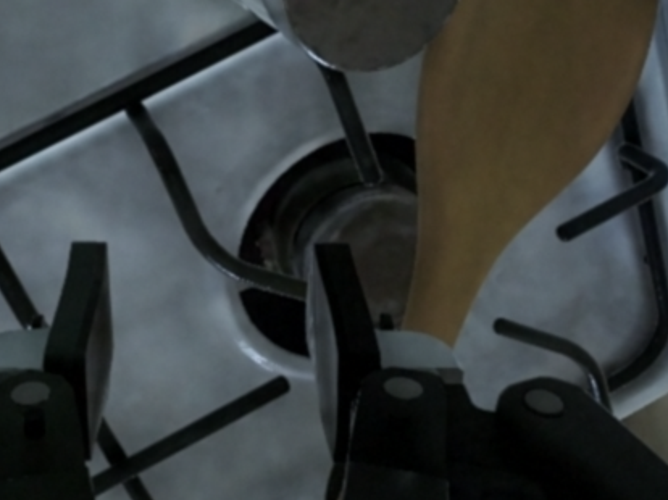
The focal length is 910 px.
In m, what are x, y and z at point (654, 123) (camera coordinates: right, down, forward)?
(0.123, -0.051, 0.374)

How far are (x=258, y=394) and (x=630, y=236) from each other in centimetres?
18.4

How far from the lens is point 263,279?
0.30m

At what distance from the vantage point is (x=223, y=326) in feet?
1.20

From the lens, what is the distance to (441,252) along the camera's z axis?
12.09 inches

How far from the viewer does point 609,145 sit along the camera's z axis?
0.38m

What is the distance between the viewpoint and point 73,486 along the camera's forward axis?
0.11 m

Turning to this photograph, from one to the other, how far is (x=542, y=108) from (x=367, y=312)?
0.17 m

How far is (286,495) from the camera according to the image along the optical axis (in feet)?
1.38

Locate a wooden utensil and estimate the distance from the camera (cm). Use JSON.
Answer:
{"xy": [552, 12], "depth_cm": 28.5}

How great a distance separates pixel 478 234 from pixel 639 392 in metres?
0.17

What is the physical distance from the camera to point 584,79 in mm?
297

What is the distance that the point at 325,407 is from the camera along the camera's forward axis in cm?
15.9

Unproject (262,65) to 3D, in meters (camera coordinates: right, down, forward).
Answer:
(-0.026, -0.066, 0.320)
